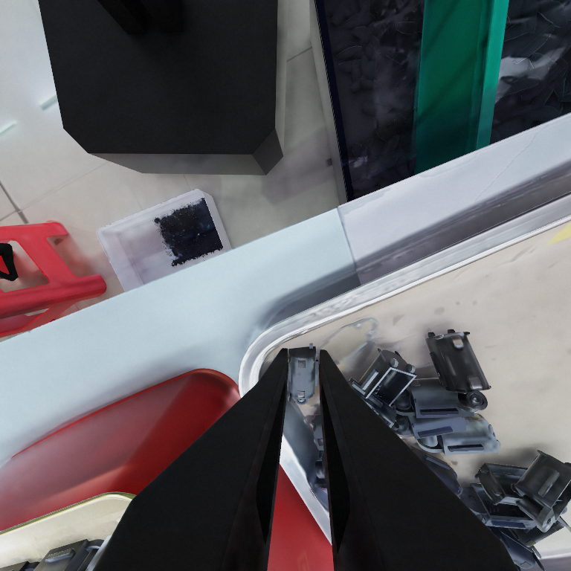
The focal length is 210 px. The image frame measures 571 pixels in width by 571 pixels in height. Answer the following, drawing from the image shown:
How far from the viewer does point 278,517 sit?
0.115 metres

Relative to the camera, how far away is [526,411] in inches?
4.68

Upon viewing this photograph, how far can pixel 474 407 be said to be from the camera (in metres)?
0.091

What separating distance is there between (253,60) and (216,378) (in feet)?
2.336

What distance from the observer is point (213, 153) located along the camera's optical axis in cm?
56.3

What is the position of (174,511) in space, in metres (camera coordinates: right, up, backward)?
(-0.019, -0.038, -0.034)

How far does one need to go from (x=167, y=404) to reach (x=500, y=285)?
183 millimetres

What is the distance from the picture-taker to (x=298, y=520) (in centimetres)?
12.8

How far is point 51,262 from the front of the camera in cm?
83.7

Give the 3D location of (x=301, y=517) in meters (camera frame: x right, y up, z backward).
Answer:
(0.010, -0.147, -0.131)

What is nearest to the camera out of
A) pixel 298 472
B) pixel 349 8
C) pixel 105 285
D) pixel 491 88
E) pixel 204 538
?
pixel 204 538

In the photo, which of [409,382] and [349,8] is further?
[349,8]

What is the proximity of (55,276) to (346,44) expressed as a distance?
4.086 feet

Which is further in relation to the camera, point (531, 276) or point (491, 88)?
point (491, 88)

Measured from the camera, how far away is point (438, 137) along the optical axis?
402 millimetres

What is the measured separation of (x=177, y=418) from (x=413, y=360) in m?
0.128

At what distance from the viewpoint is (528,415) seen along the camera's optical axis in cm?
11.9
